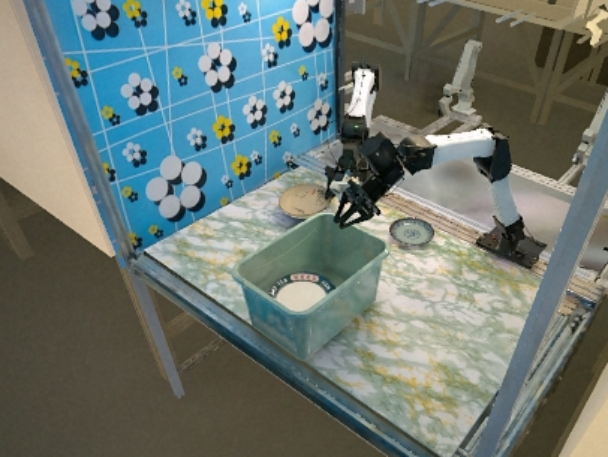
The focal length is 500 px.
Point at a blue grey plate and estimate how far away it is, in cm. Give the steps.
Position in the image: (409, 234)
Edge pixels: (389, 231), (434, 231)
Size in the image = 434 - 389 = 45 px
Physical size ~ 14.9 cm
Distance from the camera = focal length * physical size / size in the image = 500 * 14.9 / 45 = 165.6 cm
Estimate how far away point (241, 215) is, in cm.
168.3
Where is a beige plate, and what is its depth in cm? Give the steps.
Position in the image: (301, 197)
Edge pixels: (278, 201), (330, 201)
Size in the image = 330 - 278 = 52 px
Physical size ~ 17.4 cm
Distance from the camera = focal length * physical size / size in the image = 500 * 17.4 / 52 = 167.3 cm
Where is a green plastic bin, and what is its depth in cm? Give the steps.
Position in the image: (334, 246)
Edge pixels: (253, 326), (366, 230)
Size in the image = sqrt((366 - 253)**2 + (326 - 230)**2) = 148 px
Physical size ~ 38.9 cm
Distance from the camera = focal length * physical size / size in the image = 500 * 38.9 / 148 = 131.4 cm
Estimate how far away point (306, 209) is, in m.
1.664
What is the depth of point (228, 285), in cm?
142.8
